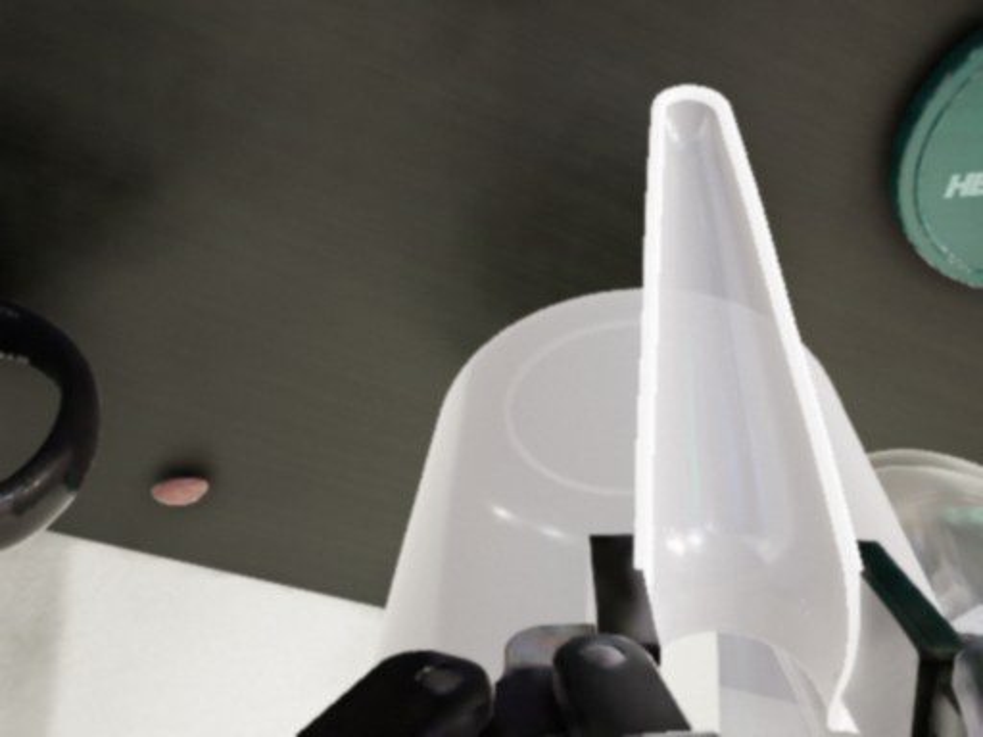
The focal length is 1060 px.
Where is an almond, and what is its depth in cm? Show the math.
Location: (183, 490)
Opposite edges: (152, 491), (205, 491)
Span in the image = 205 − 152 = 53 px
Physical span ≈ 1.7 cm
Depth = focal length × physical span ÷ span in the image = 1060 × 1.7 ÷ 53 = 34.0 cm
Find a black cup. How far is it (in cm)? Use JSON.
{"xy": [81, 402], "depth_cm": 24.7}
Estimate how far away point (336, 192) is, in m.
0.271
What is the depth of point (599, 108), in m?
0.255
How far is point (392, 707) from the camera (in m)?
0.109
